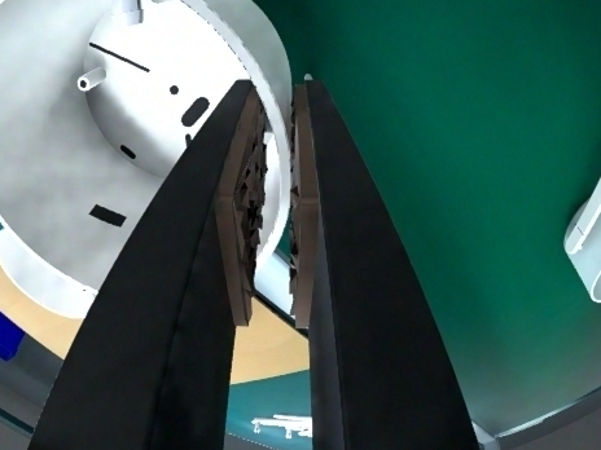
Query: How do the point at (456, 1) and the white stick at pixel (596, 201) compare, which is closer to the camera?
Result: It looks like the point at (456, 1) is nearer.
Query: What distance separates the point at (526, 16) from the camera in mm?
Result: Depth: 140 mm.
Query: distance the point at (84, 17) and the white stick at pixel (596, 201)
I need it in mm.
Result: Straight line: 313 mm.
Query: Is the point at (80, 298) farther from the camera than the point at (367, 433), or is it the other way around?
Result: Looks like the point at (80, 298).
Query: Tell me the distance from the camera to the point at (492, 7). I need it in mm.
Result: It's 140 mm away.
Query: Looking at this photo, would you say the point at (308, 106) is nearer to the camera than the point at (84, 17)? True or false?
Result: true
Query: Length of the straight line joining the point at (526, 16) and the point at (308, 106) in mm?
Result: Looks like 183 mm.
